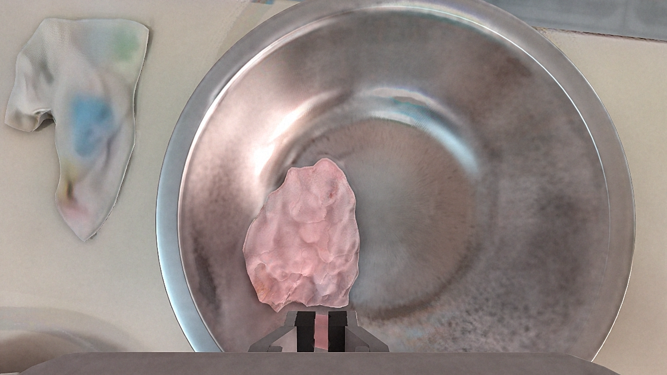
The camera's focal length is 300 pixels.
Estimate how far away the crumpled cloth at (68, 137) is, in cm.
26.6
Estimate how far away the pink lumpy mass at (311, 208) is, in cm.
24.4
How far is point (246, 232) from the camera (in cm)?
23.8
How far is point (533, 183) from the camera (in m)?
0.22
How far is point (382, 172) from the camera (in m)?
0.26
